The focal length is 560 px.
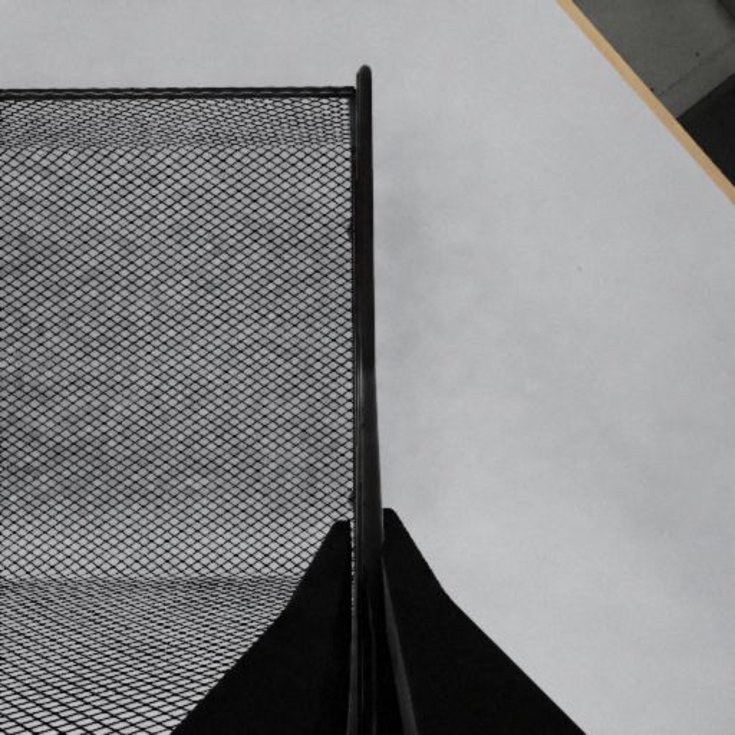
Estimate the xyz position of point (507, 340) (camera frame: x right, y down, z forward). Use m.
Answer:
(0.066, -0.013, 0.267)

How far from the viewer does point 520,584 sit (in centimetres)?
26.9

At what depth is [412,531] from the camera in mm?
269

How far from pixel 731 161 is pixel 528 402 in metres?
0.49

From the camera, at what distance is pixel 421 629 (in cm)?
6.6

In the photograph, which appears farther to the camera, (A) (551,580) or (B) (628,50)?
(B) (628,50)

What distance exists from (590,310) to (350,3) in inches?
7.20

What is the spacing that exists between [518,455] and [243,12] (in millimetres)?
246

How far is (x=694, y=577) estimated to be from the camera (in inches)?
10.54

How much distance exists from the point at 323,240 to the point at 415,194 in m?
0.05

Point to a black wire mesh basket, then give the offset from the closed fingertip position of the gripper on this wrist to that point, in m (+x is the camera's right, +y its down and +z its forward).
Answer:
[369, 639], offset (0.001, 0.005, -0.030)

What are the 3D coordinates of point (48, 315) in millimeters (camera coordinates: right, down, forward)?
(-152, -25, 269)

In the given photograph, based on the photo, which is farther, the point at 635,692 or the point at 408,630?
the point at 635,692

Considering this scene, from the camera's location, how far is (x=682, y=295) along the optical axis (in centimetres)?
26.5

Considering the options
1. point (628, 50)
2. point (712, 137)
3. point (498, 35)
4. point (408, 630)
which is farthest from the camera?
point (628, 50)

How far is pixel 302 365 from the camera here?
10.55 inches

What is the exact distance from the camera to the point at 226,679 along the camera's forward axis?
6.2 centimetres

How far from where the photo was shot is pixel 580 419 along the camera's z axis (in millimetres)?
267
